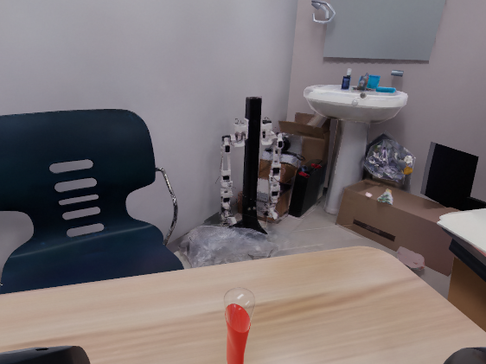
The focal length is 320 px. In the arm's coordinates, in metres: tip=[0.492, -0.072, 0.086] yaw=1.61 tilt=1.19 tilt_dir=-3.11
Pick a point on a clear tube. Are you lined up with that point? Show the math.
Clear tube: at (237, 299)
Where the gripper would land, going straight down: below the image
Offset right in the image ≈ -0.005 m
Offset up in the image ≈ 0.024 m
Image right, in the arm's axes = (cos(yaw), sin(yaw)) = (cos(1.61), sin(1.61)) = (-0.039, 0.999)
Image up, in the arm's axes = (-sin(yaw), cos(yaw)) = (-0.999, -0.039)
Move = offset right × image right + offset up × image up = -0.005 × (-0.039, 0.999) + 0.024 × (-0.999, -0.039) = (-0.024, -0.006) m
Target = tip + move = (0.492, -0.072) + (-0.024, -0.006) = (0.468, -0.078) m
Distance to move = √((-0.024)² + (-0.006)²) = 0.025 m
Lined up (within 0.02 m)? 0.025 ≥ 0.02, so no
